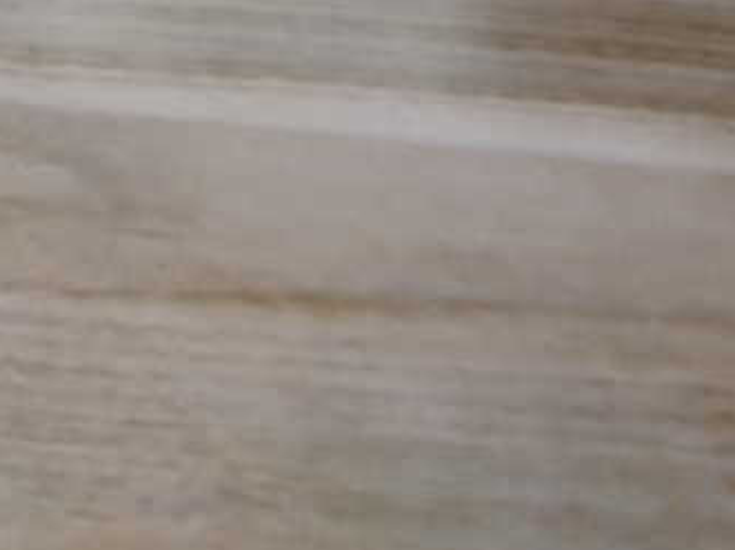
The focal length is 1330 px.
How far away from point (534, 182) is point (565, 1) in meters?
0.046

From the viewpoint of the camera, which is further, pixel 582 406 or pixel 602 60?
pixel 602 60

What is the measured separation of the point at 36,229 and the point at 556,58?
4.12 inches

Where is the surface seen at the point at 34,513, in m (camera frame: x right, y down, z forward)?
(-0.054, 0.039, 0.213)

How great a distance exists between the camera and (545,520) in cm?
21.1

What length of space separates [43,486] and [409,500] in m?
0.060

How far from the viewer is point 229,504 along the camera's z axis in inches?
8.40

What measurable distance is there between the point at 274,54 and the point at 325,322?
6.2 cm

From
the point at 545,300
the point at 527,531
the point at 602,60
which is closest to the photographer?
the point at 527,531

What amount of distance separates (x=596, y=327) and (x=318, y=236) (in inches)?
2.06

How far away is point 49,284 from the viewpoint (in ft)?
0.773

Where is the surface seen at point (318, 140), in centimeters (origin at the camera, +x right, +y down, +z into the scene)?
(-0.9, -2.5, 25.2)

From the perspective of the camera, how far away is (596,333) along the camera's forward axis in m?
0.229

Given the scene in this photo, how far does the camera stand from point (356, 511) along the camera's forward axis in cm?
21.3

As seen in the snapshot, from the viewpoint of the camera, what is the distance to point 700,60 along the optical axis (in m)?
0.261

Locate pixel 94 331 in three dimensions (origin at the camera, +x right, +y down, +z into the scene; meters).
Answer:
(-0.047, 0.010, 0.231)

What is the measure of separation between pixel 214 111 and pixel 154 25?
0.025 metres

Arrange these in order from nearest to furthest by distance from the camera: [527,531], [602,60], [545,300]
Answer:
[527,531] → [545,300] → [602,60]

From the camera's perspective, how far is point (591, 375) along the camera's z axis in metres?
0.225

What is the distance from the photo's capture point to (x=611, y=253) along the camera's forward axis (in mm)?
238

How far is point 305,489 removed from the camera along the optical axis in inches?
8.45
